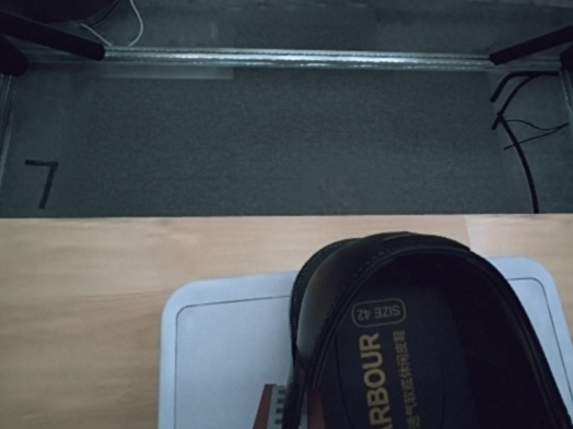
Prompt: what is distance of point [409, 158] to the camera
No need to be exact.
Response: 117 centimetres

Prompt: Check which of point [178, 278] and point [8, 198] is farther from the camera.
Response: point [8, 198]

Prompt: What is the distance between the camera and point [141, 76]? No need to be exact.
Response: 125 centimetres

Prompt: How do point [480, 295] and point [241, 2] compare, which is closer to the camera?
Response: point [480, 295]

Prompt: How far does the camera sit from point [482, 290]? No need to be exact.
Response: 11 centimetres

Prompt: distance point [8, 198] and point [178, 278]
No need to be exact.
Response: 115 centimetres

